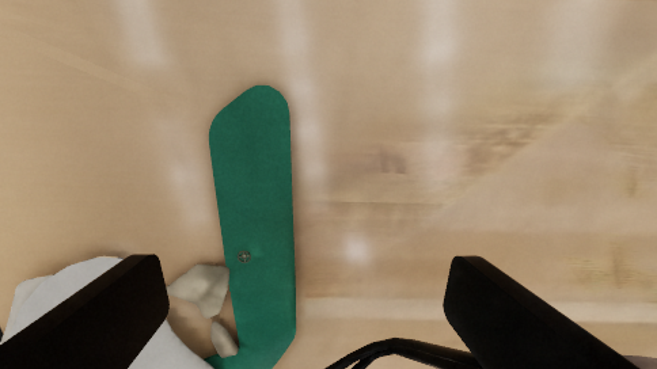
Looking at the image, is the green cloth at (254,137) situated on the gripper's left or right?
left
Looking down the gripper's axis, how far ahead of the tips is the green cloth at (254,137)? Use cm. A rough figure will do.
11 cm
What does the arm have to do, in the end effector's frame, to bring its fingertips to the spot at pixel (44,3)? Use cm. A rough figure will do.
18 cm left / 13 cm up / 11 cm forward
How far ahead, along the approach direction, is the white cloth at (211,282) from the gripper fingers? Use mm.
104 mm
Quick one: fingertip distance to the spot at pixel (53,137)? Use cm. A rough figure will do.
24 cm
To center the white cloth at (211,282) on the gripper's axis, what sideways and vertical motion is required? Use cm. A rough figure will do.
9 cm left / 9 cm down
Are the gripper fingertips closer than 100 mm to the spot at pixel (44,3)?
no
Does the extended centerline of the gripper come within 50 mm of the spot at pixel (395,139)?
no
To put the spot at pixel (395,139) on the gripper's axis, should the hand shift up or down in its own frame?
up
